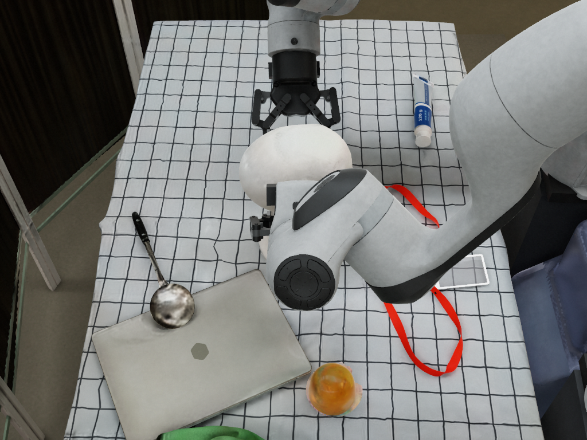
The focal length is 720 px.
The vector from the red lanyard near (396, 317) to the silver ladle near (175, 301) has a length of 0.37 m.
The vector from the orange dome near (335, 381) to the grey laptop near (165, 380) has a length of 0.27 m.
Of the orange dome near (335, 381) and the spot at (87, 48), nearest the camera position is the orange dome near (335, 381).
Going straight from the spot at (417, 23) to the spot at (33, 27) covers 0.88 m.
